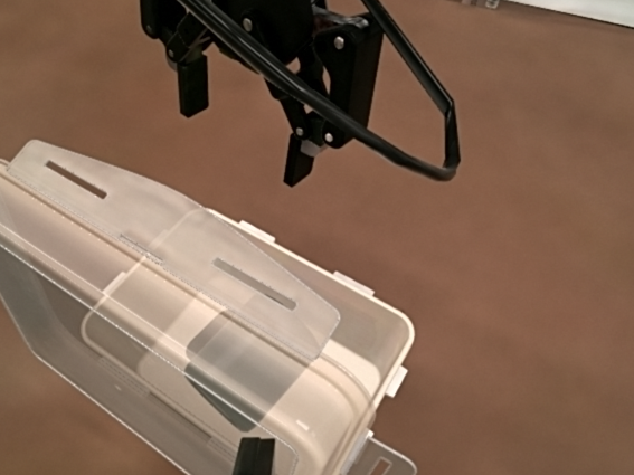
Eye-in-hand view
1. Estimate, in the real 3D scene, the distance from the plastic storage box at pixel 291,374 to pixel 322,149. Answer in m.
About 0.14 m.
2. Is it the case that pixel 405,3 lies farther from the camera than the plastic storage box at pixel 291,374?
Yep.
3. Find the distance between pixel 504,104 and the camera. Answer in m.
Pixel 504,104 sits about 0.65 m away.
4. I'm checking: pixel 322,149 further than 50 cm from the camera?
Nope.
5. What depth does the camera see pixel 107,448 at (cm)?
Pixel 107,448 sits about 36 cm away.
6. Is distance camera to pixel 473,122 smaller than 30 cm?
Nope.
